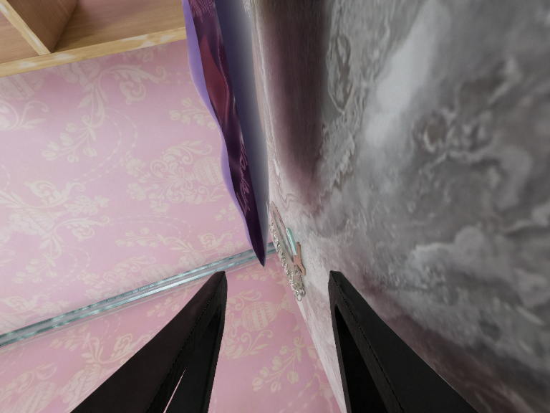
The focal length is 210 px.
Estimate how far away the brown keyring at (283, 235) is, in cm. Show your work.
Physical size ≈ 14.9 cm
Opposite edges: (271, 201), (305, 294)
Size in the image = √((305 − 271)² + (294 − 201)²) = 99 px
Depth = focal length × physical size ÷ size in the image = 210 × 14.9 ÷ 99 = 31.6 cm
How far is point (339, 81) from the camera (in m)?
0.07
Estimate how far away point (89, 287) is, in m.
0.64
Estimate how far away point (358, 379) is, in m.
0.08
